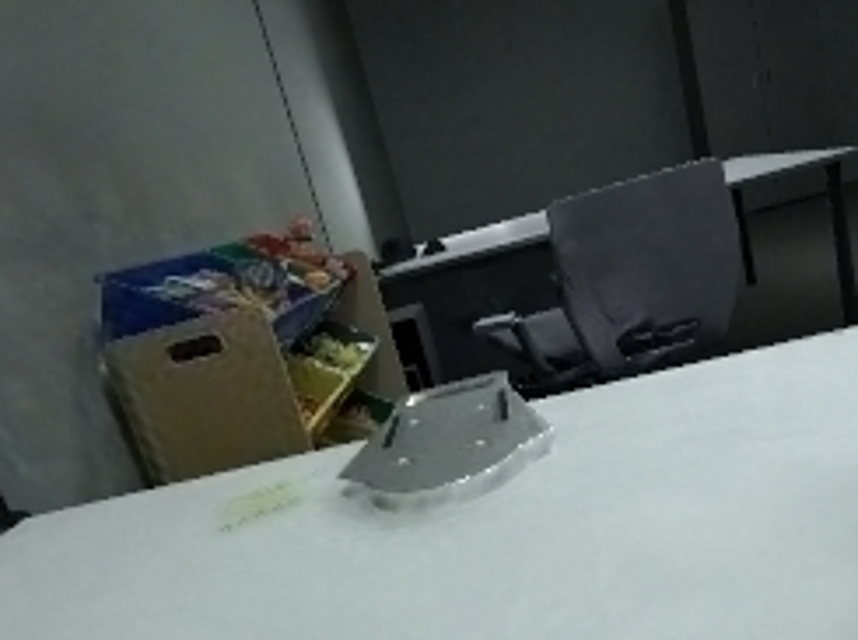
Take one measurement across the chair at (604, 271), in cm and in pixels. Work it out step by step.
Actual size ~ 42.3 cm
Opposite edges: (582, 192), (633, 370)
Size in the image = sqrt((633 - 582)**2 + (370 - 192)**2) = 185 px
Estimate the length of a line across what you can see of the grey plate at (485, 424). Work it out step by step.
Actual size ~ 18.7 cm
Opposite edges: (340, 472), (546, 421)
Size in the image = sqrt((546 - 340)**2 + (472 - 421)**2) = 212 px
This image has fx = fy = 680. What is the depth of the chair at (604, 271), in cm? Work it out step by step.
Depth = focal length * actual size / size in the image = 680 * 42.3 / 185 = 155.5 cm
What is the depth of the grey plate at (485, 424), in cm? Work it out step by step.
Depth = focal length * actual size / size in the image = 680 * 18.7 / 212 = 60.0 cm
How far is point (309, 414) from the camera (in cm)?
129.1
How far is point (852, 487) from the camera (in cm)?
40.4
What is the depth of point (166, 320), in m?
1.111
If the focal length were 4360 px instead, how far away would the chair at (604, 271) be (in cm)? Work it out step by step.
Depth = focal length * actual size / size in the image = 4360 * 42.3 / 185 = 996.9 cm
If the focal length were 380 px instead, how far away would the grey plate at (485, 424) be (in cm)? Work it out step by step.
Depth = focal length * actual size / size in the image = 380 * 18.7 / 212 = 33.5 cm
